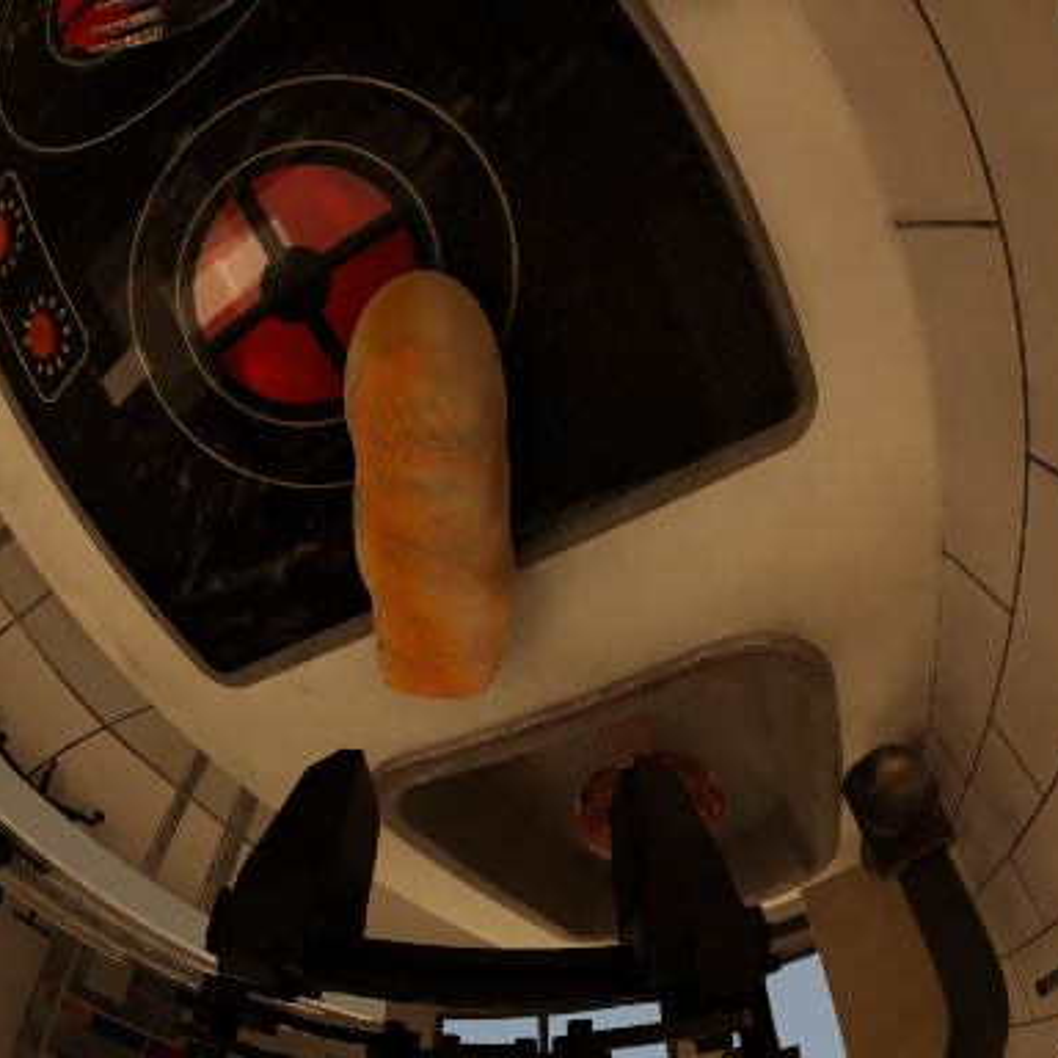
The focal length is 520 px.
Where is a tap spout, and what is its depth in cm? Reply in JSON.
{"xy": [949, 899], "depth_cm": 10.7}
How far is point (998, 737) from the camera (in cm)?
11.0
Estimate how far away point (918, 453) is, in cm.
11.2
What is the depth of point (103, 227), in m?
0.08
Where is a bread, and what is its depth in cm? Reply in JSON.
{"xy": [447, 398], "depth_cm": 8.0}
